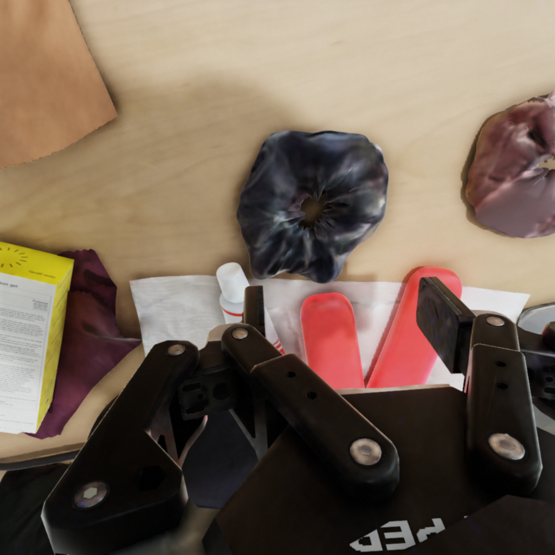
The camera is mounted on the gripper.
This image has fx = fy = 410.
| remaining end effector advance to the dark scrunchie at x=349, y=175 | 7.4 cm |
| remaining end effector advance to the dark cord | 10.1 cm |
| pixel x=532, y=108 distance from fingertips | 14.7 cm |
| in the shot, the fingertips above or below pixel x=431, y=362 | above |
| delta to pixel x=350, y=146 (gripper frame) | right by 1.7 cm, up by 5.3 cm, forward by 8.0 cm |
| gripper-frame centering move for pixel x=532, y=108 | right by 10.7 cm, up by 7.3 cm |
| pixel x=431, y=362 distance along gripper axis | 9.0 cm |
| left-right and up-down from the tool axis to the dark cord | left by 20.0 cm, down by 19.1 cm |
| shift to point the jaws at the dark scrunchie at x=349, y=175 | right by 1.6 cm, up by 3.8 cm |
